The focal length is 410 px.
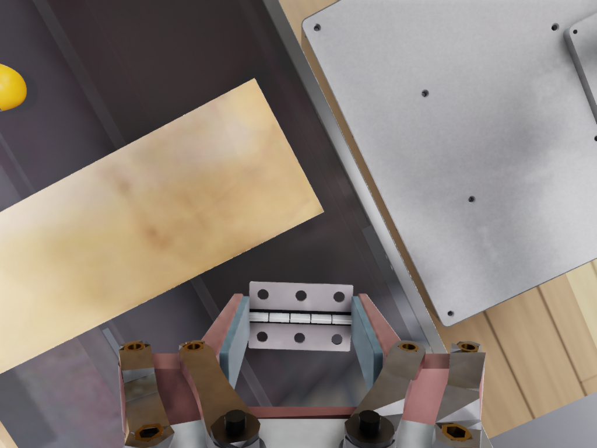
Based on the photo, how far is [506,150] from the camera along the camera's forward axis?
2.177 feet

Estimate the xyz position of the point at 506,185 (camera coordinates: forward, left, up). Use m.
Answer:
(0.672, -0.339, 0.062)

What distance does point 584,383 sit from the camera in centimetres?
115.1

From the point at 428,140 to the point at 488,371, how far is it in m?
0.793

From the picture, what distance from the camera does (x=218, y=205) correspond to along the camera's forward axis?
22.5 centimetres

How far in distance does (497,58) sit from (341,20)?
249 mm

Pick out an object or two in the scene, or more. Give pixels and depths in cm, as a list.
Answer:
- silver metal hinge (307, 317): 19.4 cm
- long light wooden plank (245, 166): 22.1 cm

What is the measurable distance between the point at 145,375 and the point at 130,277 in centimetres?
12.8

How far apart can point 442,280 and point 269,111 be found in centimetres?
56.6

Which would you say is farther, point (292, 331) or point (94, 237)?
point (94, 237)

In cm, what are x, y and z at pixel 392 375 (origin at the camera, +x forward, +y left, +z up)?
(11.2, -2.6, -4.1)

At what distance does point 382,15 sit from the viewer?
633mm

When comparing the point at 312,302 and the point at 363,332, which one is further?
the point at 312,302

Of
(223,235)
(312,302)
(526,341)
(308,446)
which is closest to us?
(308,446)

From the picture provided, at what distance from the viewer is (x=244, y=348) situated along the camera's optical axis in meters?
0.178

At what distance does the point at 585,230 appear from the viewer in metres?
0.683

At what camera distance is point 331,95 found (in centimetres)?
67.5

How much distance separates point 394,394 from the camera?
102 mm
